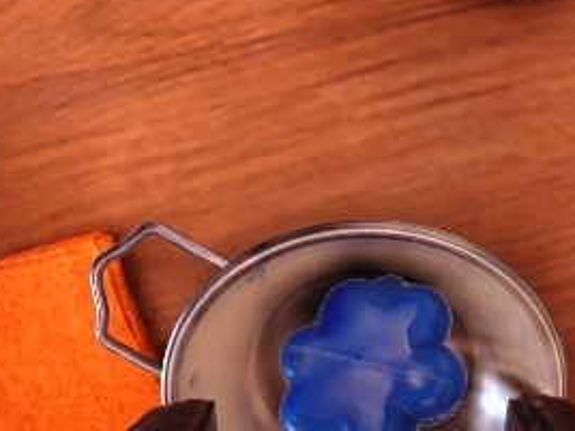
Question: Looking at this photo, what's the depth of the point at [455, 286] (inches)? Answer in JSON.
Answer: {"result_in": 4.8}

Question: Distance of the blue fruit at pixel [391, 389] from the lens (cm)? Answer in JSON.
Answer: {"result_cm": 9.9}

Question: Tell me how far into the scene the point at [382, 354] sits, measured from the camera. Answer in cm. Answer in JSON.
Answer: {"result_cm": 10.5}

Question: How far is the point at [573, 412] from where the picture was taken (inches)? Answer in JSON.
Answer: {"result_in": 2.8}

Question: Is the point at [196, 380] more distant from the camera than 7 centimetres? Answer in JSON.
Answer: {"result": true}

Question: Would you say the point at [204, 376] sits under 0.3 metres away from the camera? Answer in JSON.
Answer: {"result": true}

